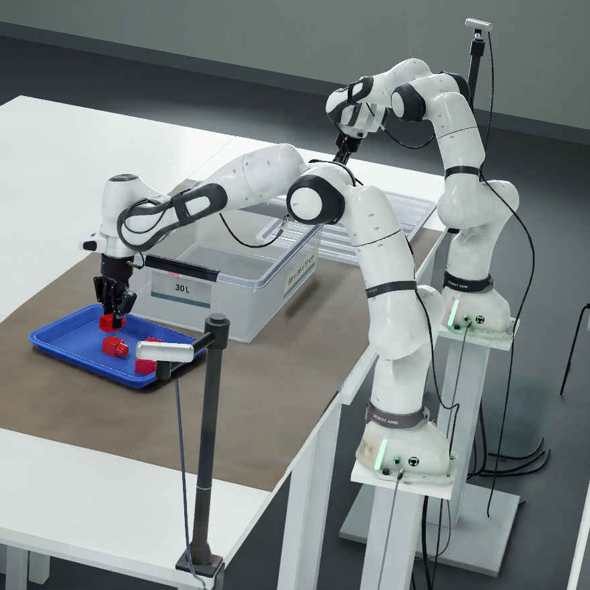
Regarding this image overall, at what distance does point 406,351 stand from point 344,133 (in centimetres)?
151.7

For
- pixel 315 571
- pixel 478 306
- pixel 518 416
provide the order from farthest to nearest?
pixel 518 416 > pixel 478 306 > pixel 315 571

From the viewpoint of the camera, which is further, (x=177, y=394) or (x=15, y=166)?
(x=15, y=166)

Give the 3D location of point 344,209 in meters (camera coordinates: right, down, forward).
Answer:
(0.101, -0.175, 3.024)

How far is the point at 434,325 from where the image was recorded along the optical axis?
122.74 inches

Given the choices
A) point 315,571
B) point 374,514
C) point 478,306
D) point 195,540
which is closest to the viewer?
point 195,540

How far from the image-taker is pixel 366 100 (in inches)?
162.63

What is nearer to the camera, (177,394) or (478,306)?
(177,394)

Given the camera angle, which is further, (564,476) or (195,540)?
(564,476)

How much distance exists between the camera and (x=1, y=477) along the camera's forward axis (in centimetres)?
281.6

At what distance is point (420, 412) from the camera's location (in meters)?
3.172

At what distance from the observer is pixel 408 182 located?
4.654m

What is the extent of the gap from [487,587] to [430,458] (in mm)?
936

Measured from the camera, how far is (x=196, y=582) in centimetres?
258.6

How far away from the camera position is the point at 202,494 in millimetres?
2549

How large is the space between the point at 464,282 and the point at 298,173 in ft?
3.084

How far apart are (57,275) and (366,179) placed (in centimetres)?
128.1

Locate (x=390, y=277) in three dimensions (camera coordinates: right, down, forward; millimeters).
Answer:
(198, -37, 3045)

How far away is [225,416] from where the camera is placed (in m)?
3.114

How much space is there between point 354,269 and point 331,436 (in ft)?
2.315

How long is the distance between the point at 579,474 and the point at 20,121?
2.119 m

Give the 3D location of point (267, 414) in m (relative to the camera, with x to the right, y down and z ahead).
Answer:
(-0.059, 0.254, 3.143)

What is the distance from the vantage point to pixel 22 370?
10.545 ft
